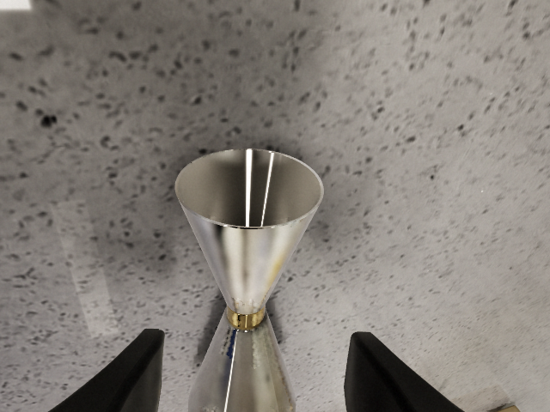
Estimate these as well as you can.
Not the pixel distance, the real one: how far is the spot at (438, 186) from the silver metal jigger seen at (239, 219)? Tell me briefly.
The distance is about 0.091 m.
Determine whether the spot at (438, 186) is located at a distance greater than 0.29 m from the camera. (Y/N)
N
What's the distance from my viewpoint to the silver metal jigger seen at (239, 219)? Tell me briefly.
Close to 0.140 m.
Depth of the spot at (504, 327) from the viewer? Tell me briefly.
Roughly 0.288 m.
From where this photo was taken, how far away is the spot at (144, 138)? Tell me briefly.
That's 0.121 m.
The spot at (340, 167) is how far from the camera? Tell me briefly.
About 0.152 m.
